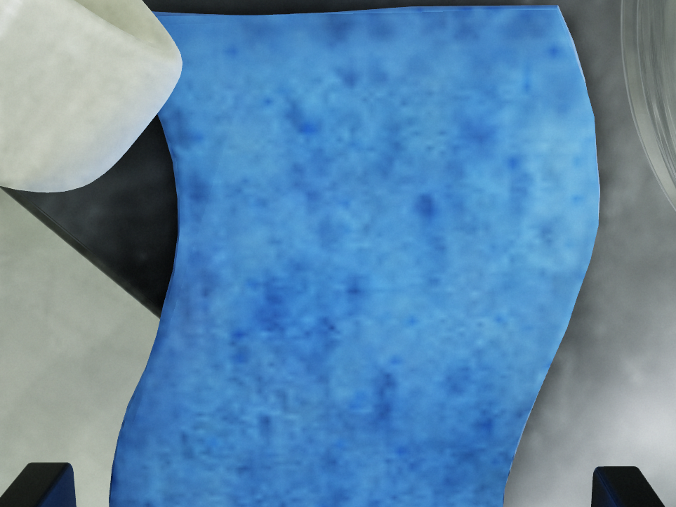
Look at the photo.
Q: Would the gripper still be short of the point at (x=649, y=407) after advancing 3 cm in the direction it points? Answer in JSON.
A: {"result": false}
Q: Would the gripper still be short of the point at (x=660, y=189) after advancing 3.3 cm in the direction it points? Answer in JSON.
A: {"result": false}
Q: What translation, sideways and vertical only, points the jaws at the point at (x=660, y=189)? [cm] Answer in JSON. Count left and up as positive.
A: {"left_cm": -6.1, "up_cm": 5.2}
